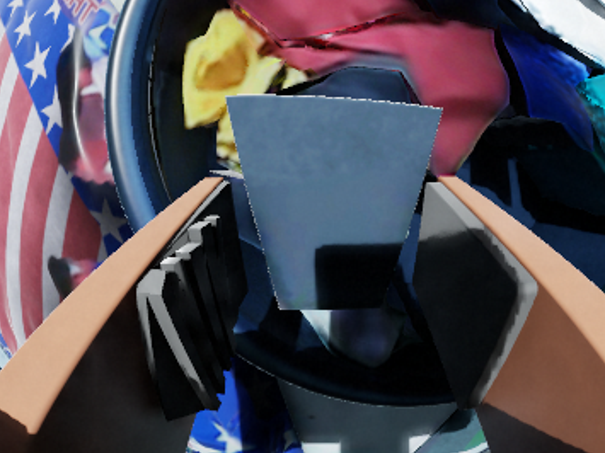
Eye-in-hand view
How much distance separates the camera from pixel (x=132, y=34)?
0.079m.
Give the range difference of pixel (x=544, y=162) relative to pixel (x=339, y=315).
0.020m.
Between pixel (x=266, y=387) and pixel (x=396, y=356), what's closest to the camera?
Pixel (x=396, y=356).
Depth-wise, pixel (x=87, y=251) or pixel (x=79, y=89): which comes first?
Pixel (x=79, y=89).
